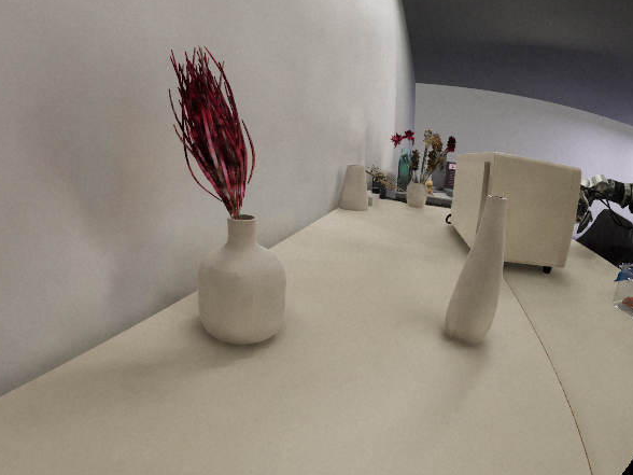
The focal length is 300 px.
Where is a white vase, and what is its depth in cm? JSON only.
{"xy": [354, 200], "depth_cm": 78.9}
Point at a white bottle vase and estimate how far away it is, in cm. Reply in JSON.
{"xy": [240, 274], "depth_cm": 21.2}
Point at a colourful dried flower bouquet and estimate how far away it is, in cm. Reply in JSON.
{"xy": [431, 141], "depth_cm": 78.2}
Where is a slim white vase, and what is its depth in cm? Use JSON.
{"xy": [469, 317], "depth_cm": 20.7}
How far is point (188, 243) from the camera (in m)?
0.327
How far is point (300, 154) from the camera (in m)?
0.571
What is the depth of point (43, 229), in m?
0.173
